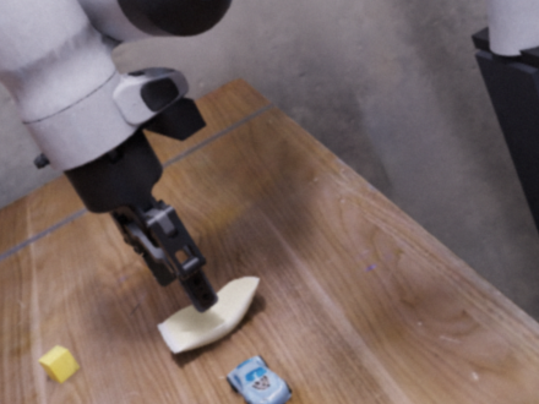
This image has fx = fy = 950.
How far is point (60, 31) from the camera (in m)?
0.714
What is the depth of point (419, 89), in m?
1.623
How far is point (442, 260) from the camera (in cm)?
80.6
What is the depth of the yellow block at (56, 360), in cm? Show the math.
Physical size ≈ 3.3 cm
Edge pixels: (49, 351), (69, 376)
Size in pixels = sqrt((69 - 49)^2 + (376 - 351)^2) = 32 px
Distance from the camera = focal length * physical size / size in pixels = 950 * 3.3 / 32 = 98.0 cm
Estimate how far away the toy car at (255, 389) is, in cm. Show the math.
Physical size ≈ 3.1 cm
Edge pixels: (245, 399), (274, 373)
Size in pixels = sqrt((274 - 245)^2 + (399 - 373)^2) = 39 px
Distance from the camera = focal length * physical size / size in pixels = 950 * 3.1 / 39 = 75.5 cm
